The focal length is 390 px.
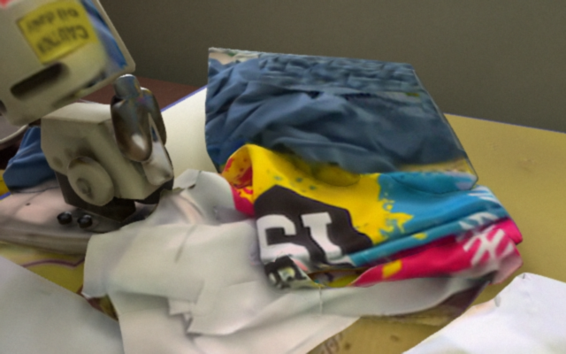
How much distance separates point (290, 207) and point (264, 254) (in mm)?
41

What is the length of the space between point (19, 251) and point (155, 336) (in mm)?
134

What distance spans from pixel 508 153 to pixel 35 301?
41.8 cm

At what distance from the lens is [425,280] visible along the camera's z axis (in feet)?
0.747

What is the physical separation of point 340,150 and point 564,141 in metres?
0.283

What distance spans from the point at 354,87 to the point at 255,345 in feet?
0.738

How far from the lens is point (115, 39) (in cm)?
21.1

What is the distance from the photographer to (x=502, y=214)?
25.0 centimetres

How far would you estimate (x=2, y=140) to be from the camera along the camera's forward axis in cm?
40.2

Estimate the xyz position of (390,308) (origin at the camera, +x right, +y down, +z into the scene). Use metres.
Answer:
(0.061, 0.074, 0.221)

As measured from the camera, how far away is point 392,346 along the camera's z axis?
20.9cm

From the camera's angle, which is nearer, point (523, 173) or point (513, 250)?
point (513, 250)

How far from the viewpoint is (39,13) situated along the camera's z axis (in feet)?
0.588

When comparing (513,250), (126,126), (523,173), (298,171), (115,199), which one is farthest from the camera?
(523,173)

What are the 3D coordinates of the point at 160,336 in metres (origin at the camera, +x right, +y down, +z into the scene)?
(-0.064, 0.083, 0.205)

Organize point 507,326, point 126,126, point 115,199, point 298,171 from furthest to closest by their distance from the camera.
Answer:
point 298,171 → point 115,199 → point 126,126 → point 507,326

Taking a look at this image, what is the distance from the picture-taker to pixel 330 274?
0.829 ft

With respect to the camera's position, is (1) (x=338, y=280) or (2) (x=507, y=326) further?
(1) (x=338, y=280)

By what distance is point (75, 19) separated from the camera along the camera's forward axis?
0.623ft

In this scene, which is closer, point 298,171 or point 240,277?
point 240,277

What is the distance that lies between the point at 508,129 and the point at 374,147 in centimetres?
23.6

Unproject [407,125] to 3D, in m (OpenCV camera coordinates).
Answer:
(0.095, -0.040, 0.300)

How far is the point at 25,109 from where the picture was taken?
191mm
